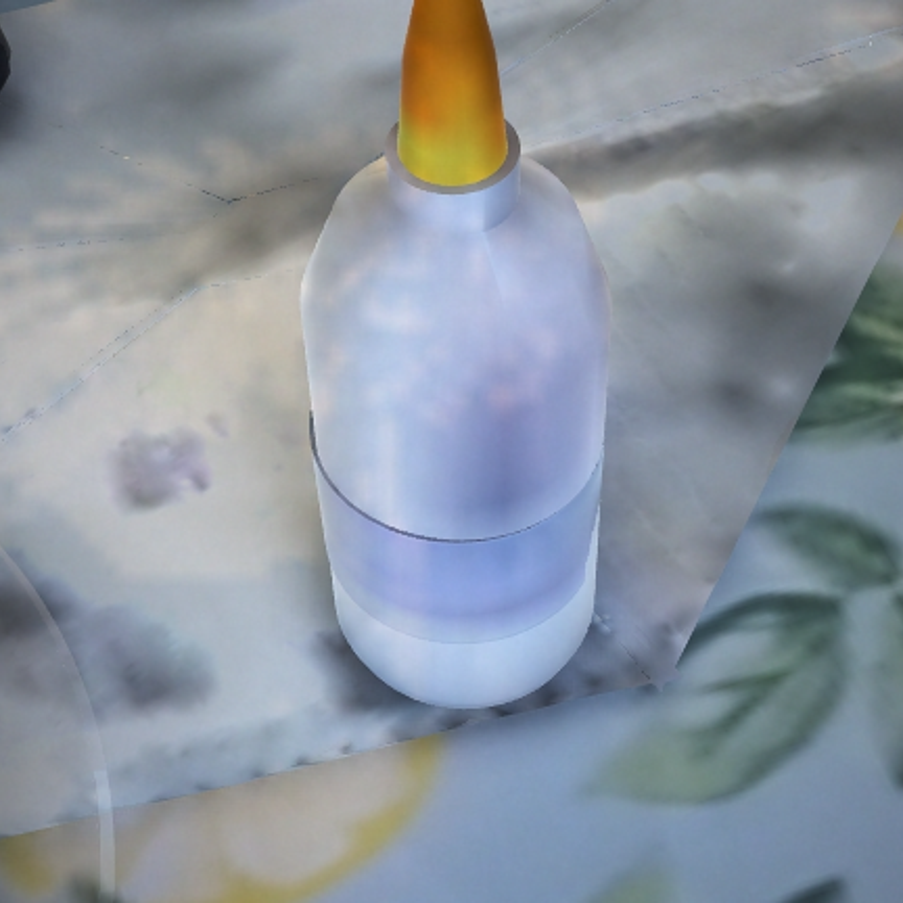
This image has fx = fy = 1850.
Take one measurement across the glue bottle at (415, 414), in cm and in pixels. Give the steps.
True span ≈ 4.6 cm
Edges: (309, 417), (605, 411)
Span in pixels = √((605 − 309)² + (417 − 411)²) = 296 px
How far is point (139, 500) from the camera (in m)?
0.359
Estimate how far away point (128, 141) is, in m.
0.427
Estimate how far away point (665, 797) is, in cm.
31.7
